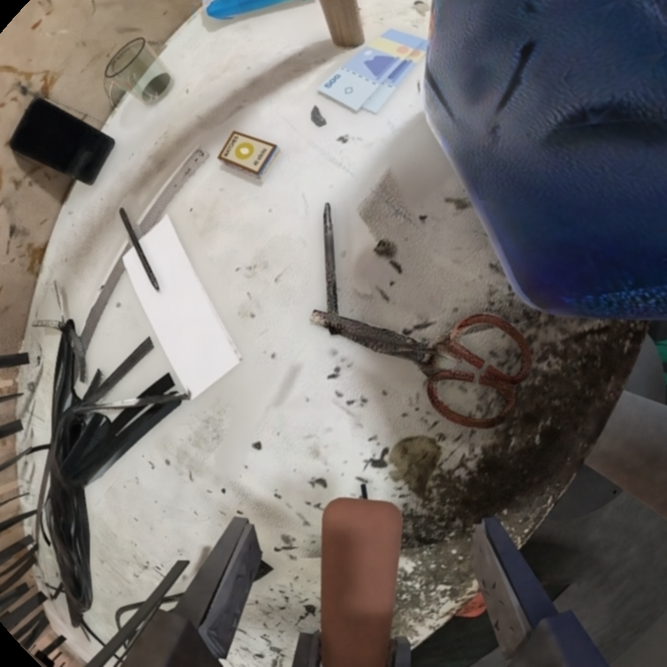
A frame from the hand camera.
The forward offset of pixel <185, 263> from the gripper's fingertips along the gripper's axis is 0.226 m.
The planar move that aligns the end effector with the scissors seen at <391, 342> is 0.021 m to the right and 0.022 m up.
Measured along the approach axis, the fingertips are short of the blue banknotes seen at <385, 51> by 0.240 m.
The scissors seen at <391, 342> lie ahead of the gripper tips, along the gripper axis, by 0.196 m.
The Euclidean distance from the gripper fingertips to the white paper slip seen at <182, 329> is 0.287 m.
The up/down offset of the blue banknotes seen at <385, 51> from the tool axis, in the end effector's frame, is 0.336 m up.
The forward distance from the fingertips along the approach axis to pixel <178, 185> is 0.242 m.
The distance from the fingertips to pixel <269, 151> is 0.311 m.
